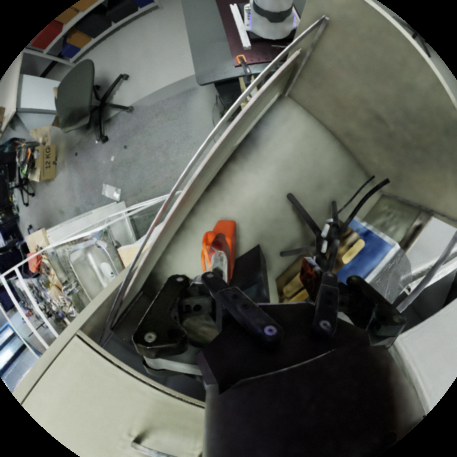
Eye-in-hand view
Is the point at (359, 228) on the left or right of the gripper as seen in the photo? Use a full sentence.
The lateral correction needed for the point at (359, 228) is to the right.
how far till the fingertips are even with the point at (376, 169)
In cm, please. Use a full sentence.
Along the tool axis, the point at (376, 169) sits beyond the tool tip by 14.5 cm.
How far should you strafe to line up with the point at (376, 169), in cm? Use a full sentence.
Seen from the wrist camera, the point at (376, 169) is offset from the fingertips by 25.7 cm right.
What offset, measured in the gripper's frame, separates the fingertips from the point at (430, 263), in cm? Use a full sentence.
From the current fingertip position, the point at (430, 263) is reached by moving 34.3 cm right, 4.3 cm down and 1.9 cm forward.
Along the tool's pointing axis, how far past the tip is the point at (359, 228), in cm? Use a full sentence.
The remaining forward travel before the fingers are even with the point at (359, 228) is 15.9 cm.
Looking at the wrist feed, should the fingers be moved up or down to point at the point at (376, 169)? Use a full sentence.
In image space, the end effector points at the point at (376, 169) after moving up.
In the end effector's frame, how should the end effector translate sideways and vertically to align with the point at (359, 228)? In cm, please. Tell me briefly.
The gripper should go 24.1 cm right and 1.8 cm down.
